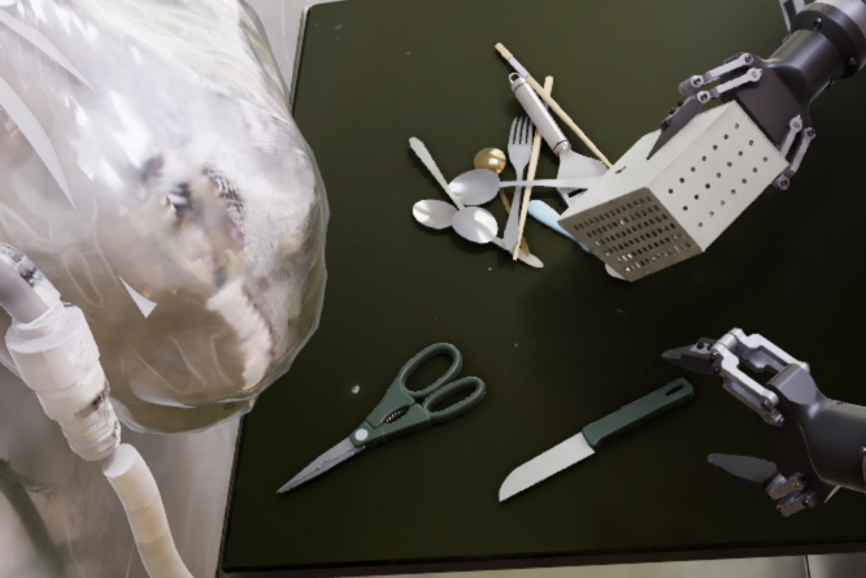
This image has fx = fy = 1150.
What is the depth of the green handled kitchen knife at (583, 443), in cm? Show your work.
Actual size: about 17.6 cm
Edge pixels: (499, 490), (689, 384)
Apparent size = sqrt((689 - 499)^2 + (490 - 384)^2) = 218 px
Depth = focal length * actual size / apparent size = 1150 * 17.6 / 218 = 92.8 cm
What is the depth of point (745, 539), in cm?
86.2
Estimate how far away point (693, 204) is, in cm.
81.4
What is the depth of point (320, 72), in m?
1.253
